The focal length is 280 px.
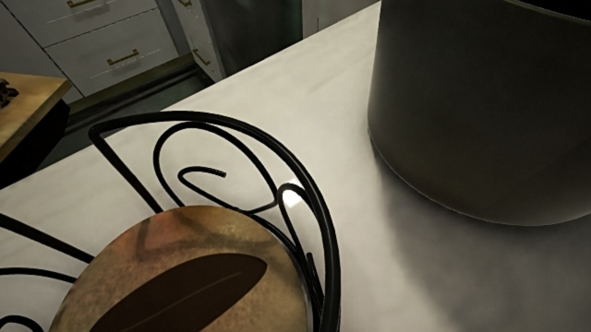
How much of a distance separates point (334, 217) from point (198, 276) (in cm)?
7.8

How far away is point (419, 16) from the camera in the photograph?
10.0 centimetres

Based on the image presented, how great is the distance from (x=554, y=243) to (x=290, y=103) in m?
0.177

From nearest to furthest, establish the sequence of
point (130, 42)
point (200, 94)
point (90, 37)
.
point (200, 94) → point (90, 37) → point (130, 42)

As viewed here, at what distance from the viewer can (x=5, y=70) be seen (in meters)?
1.174

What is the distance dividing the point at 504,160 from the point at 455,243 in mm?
58

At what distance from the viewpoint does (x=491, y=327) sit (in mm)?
125

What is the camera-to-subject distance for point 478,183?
0.412 feet

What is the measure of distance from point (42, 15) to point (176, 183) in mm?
1492

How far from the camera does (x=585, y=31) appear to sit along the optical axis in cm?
6.5

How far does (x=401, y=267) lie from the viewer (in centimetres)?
14.1

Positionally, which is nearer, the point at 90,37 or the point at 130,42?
the point at 90,37

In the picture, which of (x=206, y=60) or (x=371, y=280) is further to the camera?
(x=206, y=60)

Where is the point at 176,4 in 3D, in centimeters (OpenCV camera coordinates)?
(-53.9, -73.7, 126.4)

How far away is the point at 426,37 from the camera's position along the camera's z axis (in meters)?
0.101

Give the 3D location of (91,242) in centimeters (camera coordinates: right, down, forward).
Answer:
(-11.4, 4.2, 15.5)

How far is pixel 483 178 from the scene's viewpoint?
0.122 meters
